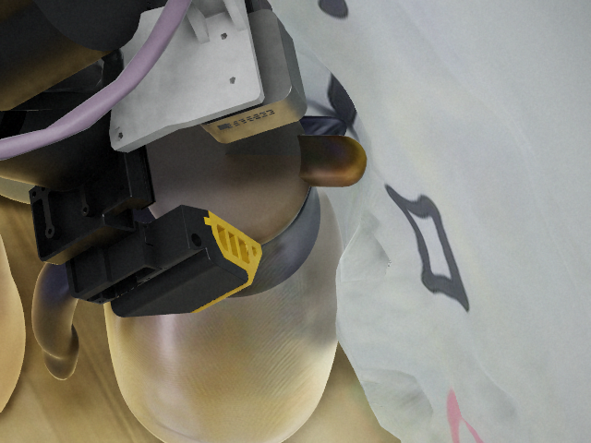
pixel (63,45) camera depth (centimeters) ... 58
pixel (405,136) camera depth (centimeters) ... 69
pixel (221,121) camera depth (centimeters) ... 67
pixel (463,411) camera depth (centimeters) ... 78
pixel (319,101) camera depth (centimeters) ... 82
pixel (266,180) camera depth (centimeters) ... 76
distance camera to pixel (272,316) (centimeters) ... 83
